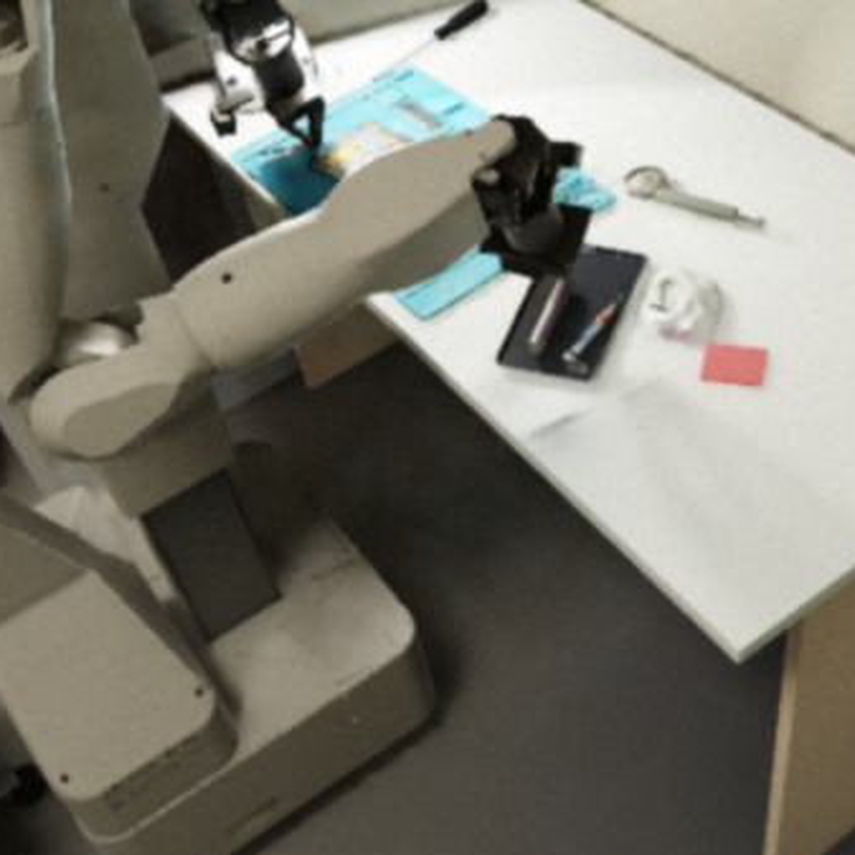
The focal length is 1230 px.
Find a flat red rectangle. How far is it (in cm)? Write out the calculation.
Position in the image: (714, 364)
Opposite edges: (703, 361), (766, 368)
Size in the image = √((766 - 703)² + (368 - 361)²) = 63 px
Actual size ≈ 6.4 cm
Depth = focal length · actual size / size in the image = 1230 · 6.4 / 63 = 125.0 cm
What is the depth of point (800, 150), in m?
1.49
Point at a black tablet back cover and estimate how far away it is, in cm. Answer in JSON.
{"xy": [612, 267], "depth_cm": 138.2}
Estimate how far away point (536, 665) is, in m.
1.90
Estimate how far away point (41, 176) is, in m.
0.94
